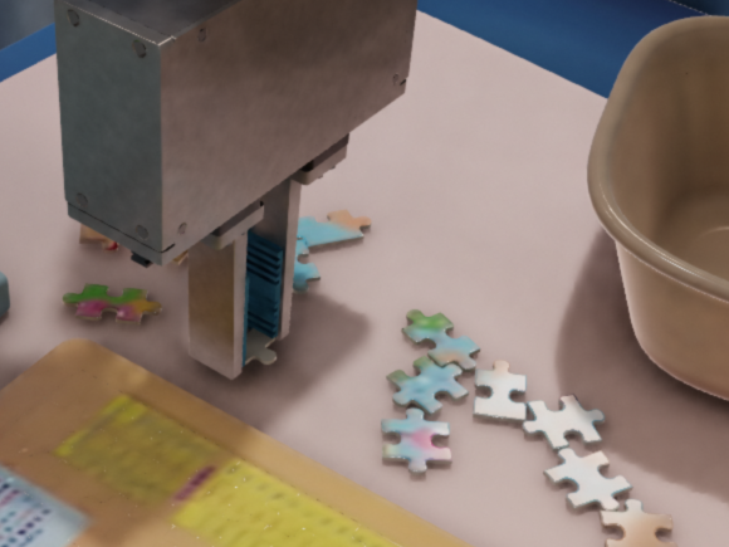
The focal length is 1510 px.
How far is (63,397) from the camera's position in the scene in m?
0.580

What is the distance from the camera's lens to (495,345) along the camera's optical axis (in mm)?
636

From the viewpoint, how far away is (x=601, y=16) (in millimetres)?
861

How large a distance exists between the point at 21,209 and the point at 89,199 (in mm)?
192

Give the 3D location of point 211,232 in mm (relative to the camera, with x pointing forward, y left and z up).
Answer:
(523, 53, 14)

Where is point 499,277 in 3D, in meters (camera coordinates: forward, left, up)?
(0.671, -0.059, -0.002)

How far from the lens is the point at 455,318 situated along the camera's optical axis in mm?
647

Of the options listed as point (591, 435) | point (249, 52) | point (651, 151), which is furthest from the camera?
point (651, 151)

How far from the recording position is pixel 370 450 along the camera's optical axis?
0.581m

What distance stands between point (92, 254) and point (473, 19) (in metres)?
0.292

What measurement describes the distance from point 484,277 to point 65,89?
0.818 ft

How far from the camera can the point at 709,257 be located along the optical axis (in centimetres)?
68.9

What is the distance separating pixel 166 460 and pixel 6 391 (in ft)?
0.237

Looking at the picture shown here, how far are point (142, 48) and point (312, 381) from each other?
0.657 ft

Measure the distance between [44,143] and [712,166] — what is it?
1.026 ft

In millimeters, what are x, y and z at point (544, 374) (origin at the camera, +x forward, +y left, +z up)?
(624, -74, -41)

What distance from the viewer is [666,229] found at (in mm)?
693

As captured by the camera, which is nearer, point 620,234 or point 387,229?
point 620,234

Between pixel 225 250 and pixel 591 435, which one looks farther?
pixel 591 435

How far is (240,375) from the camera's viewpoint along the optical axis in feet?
1.993

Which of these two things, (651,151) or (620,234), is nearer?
(620,234)

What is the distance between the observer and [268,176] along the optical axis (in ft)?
1.728

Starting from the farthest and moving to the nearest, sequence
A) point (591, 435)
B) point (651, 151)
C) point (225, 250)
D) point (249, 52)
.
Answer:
point (651, 151)
point (591, 435)
point (225, 250)
point (249, 52)
